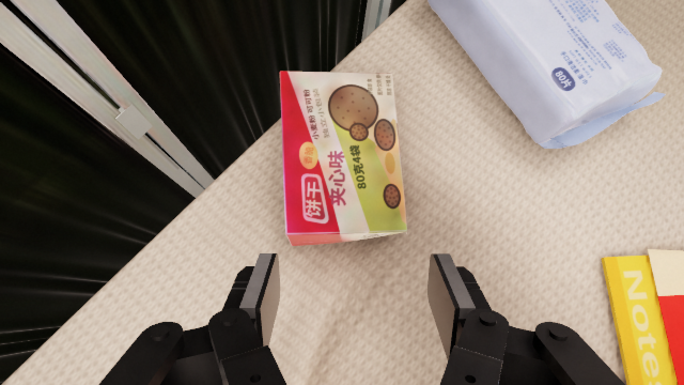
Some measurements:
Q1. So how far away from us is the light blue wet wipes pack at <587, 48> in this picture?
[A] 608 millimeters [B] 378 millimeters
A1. [B] 378 millimeters

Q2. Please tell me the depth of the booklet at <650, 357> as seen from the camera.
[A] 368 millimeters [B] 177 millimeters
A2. [A] 368 millimeters

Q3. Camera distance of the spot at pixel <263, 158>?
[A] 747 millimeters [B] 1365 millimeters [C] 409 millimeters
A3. [C] 409 millimeters

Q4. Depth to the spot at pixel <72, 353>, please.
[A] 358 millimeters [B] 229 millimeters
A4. [A] 358 millimeters

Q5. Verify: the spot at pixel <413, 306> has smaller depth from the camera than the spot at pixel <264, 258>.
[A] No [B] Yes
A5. [A] No

